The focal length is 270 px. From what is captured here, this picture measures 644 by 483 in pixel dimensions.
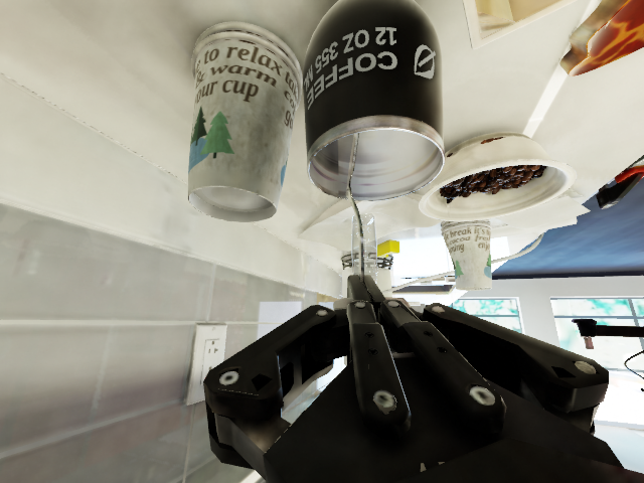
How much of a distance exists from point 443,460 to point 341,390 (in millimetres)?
30

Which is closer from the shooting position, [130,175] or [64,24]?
[64,24]

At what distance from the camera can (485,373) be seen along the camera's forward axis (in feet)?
0.346

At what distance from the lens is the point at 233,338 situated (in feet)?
1.683

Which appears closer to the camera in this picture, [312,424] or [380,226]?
[312,424]

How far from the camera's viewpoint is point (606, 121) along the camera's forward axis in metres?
0.275

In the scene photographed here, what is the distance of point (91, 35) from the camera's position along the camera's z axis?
201 millimetres

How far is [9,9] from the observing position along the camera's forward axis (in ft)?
0.607

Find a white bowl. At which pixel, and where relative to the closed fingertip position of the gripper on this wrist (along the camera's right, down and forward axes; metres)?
[527,151], offset (0.179, -0.120, 0.094)

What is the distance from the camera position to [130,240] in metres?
0.344

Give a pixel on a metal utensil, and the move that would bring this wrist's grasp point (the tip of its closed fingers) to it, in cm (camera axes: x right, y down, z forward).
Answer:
[360,267], offset (0.0, -1.6, -1.3)

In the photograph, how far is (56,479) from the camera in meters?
0.259

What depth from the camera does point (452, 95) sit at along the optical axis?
0.811ft

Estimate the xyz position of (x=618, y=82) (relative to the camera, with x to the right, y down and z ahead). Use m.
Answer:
(0.253, -0.136, 0.231)

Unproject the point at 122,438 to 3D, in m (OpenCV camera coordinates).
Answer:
(-0.234, 0.230, 0.316)

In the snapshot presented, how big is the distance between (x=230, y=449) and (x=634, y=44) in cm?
33.2

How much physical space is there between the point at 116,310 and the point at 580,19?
0.501 m

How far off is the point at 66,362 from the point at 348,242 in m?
0.506

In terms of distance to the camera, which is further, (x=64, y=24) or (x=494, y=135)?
(x=494, y=135)
